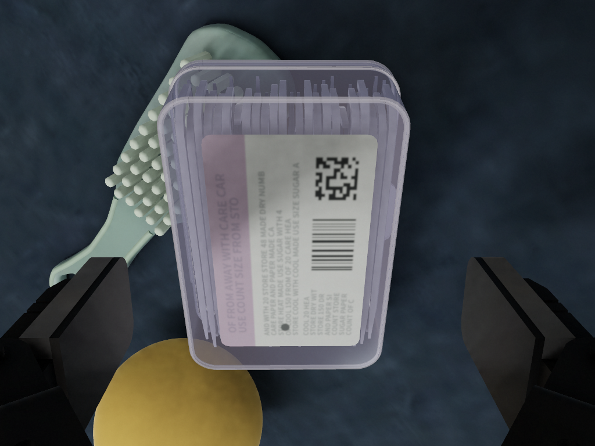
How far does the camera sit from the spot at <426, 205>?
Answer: 6.4 inches
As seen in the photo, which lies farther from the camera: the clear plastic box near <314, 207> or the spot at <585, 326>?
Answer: the spot at <585, 326>
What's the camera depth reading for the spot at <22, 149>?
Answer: 8.8 inches
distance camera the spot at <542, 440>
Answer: 2.4 inches
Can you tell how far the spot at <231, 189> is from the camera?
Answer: 5.3 inches
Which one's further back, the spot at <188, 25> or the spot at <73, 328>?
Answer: the spot at <188, 25>
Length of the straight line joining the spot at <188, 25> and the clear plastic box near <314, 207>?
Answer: 2.8 inches
